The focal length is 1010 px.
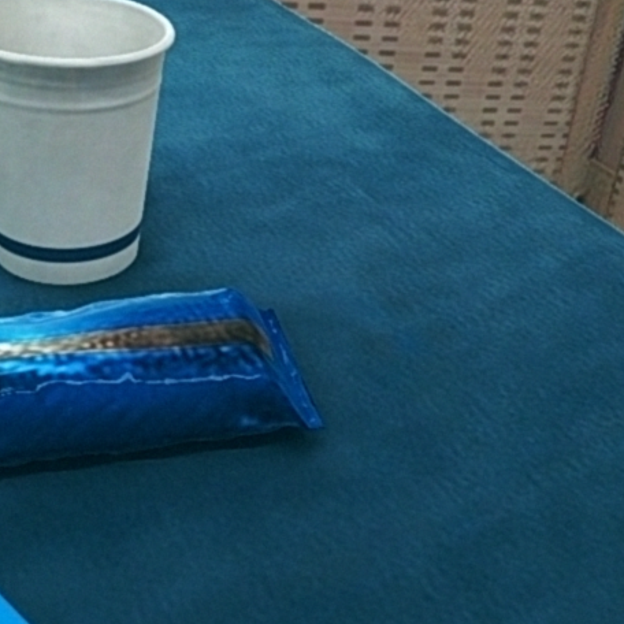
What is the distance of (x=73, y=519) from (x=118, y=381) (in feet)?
0.122

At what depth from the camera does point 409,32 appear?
0.795 m

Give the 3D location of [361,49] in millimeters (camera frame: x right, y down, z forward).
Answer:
(40, -209, 793)

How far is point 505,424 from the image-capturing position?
314 millimetres

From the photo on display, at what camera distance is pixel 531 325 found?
0.364m

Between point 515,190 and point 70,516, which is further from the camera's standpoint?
point 515,190

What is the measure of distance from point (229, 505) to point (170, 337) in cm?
5.0

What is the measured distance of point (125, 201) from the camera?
345 millimetres

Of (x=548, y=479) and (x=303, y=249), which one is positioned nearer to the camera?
(x=548, y=479)

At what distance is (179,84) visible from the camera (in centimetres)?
52.3

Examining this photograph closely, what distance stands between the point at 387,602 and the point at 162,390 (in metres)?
0.081

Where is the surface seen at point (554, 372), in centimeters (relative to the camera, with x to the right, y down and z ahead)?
(8.3, 2.1, 34.0)

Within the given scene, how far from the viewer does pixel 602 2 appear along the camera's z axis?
82.0 centimetres

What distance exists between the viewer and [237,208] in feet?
1.361

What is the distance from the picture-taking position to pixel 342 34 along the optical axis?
0.782 m

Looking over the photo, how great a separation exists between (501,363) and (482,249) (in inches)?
3.10

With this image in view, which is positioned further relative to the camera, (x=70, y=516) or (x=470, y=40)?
(x=470, y=40)
